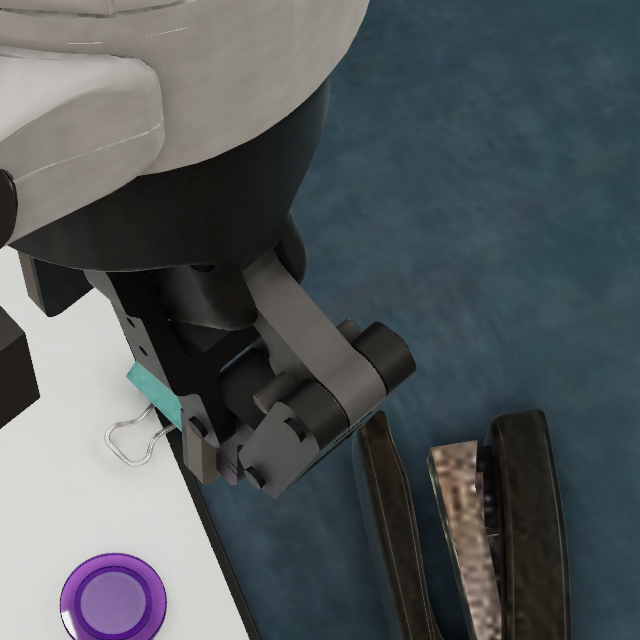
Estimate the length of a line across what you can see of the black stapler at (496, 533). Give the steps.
Actual size ≈ 3.4 cm
Edge pixels: (447, 542), (563, 521)
Size in the image = sqrt((563 - 447)^2 + (542 - 521)^2) = 118 px
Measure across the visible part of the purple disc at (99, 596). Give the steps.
Actual size ≈ 3.0 cm
Edge pixels: (60, 596), (167, 596)
Size in the image = 167 - 60 = 107 px
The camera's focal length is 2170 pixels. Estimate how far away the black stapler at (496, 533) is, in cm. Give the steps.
Distance from the camera = focal length * actual size / size in the image = 2170 * 3.4 / 118 = 62.5 cm
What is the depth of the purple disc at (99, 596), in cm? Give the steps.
Distance from the camera = focal length * actual size / size in the image = 2170 * 3.0 / 107 = 60.8 cm
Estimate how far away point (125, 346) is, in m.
0.650
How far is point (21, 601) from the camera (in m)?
0.616
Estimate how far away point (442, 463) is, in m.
0.621
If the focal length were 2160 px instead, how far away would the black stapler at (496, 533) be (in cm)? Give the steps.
Distance from the camera = focal length * actual size / size in the image = 2160 * 3.4 / 118 = 62.2 cm
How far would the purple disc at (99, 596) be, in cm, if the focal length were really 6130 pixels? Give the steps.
Distance from the camera = focal length * actual size / size in the image = 6130 * 3.0 / 107 = 171.9 cm
